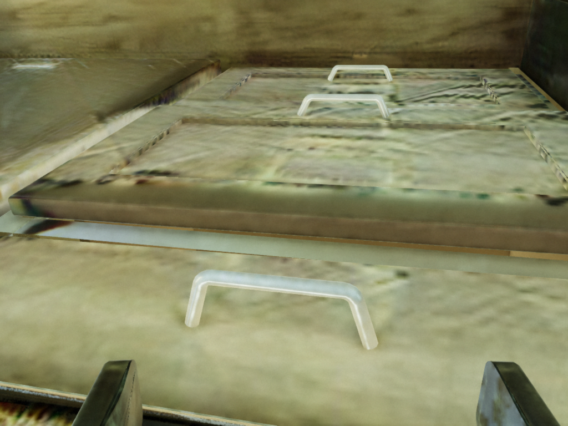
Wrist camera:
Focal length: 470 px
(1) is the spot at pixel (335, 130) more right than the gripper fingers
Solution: yes
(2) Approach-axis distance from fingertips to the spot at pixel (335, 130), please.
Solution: To be level with the spot at pixel (335, 130), the gripper must still advance 39.6 cm.
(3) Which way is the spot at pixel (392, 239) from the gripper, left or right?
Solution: The lateral correction needed for the spot at pixel (392, 239) is to the right.
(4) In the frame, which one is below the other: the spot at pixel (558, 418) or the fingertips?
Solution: In the frame, the spot at pixel (558, 418) is below the fingertips.
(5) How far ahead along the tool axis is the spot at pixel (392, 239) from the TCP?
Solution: The remaining forward travel before the fingers are even with the spot at pixel (392, 239) is 18.4 cm.
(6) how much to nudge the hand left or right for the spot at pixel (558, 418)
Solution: The lateral move that lines the hand up with the spot at pixel (558, 418) is 10.9 cm right.
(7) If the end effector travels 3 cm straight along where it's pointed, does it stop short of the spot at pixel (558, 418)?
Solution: yes
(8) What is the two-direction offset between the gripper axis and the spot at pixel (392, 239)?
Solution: To center the spot at pixel (392, 239) on the tool axis, the gripper moves 6.7 cm right and 4.9 cm down.
